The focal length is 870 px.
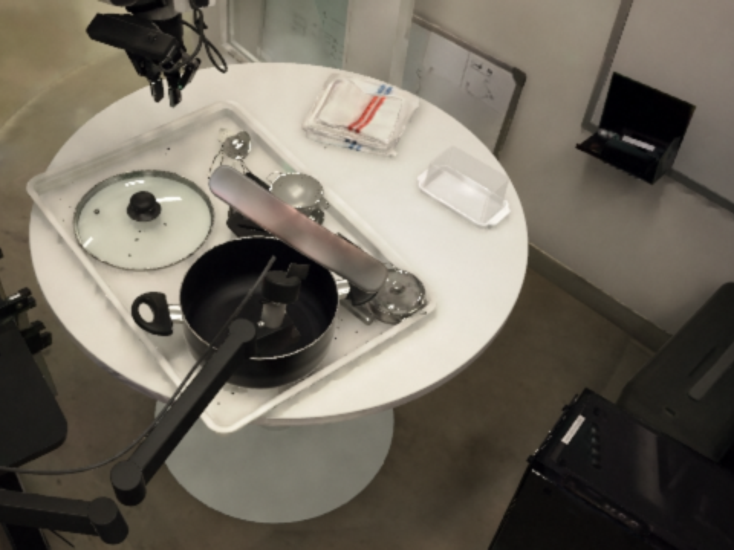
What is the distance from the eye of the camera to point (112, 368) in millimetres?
1346

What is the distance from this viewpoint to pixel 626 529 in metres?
1.52

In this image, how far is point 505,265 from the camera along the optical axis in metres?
1.58

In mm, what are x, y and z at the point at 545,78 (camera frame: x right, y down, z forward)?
(441, -487, 2181)

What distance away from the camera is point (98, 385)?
2.14 metres

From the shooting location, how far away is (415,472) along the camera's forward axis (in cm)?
207.4

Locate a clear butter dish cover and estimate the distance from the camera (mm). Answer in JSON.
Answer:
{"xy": [485, 199], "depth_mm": 1583}

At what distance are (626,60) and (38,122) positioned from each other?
1.82m

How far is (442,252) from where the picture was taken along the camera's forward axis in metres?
1.58

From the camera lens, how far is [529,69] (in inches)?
86.54

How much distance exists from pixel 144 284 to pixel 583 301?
142.6cm

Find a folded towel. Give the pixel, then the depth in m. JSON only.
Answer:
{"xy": [352, 113], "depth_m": 1.755}

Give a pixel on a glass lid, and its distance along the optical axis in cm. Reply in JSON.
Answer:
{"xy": [133, 236], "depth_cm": 148.7}

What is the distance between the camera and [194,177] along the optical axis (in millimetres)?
1638

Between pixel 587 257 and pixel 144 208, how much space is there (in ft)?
4.37

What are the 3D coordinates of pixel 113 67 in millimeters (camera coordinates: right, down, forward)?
(-883, -723, 3014)

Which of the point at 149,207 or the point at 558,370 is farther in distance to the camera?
the point at 558,370

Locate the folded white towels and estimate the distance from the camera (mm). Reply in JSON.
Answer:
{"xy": [323, 138], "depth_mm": 1750}

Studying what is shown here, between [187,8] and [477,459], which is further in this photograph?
[477,459]

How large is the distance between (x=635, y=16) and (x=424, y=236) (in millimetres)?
752

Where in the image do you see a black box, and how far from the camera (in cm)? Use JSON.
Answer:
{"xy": [633, 162], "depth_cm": 199.3}

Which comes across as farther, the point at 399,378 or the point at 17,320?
the point at 399,378
